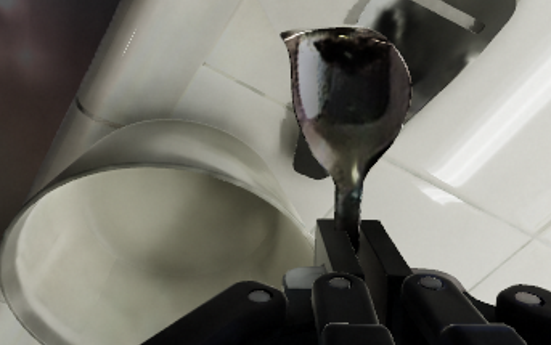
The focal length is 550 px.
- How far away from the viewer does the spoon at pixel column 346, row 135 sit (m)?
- about 0.158 m
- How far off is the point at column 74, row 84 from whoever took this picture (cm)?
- about 127.2 cm
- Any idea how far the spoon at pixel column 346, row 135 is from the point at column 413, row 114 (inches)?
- about 4.7 in
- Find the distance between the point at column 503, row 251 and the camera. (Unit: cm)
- about 33.4 cm
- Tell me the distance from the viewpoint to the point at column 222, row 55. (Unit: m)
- about 0.250 m
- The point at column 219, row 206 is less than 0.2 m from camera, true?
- no
